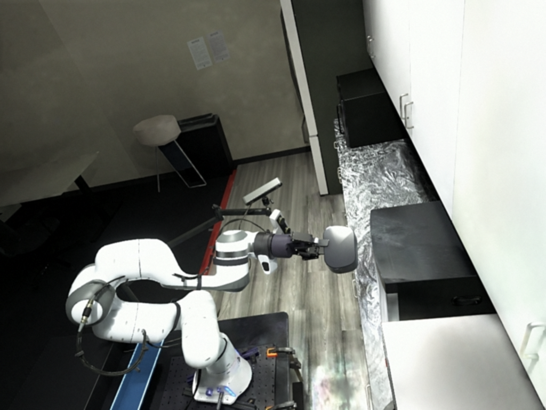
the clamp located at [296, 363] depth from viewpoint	1.35 meters.
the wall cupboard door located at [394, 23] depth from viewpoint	1.33 meters.
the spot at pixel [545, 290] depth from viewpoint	0.52 meters.
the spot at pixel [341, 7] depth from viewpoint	2.31 meters.
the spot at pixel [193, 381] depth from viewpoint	1.32 meters.
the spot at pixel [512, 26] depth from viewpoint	0.50 meters.
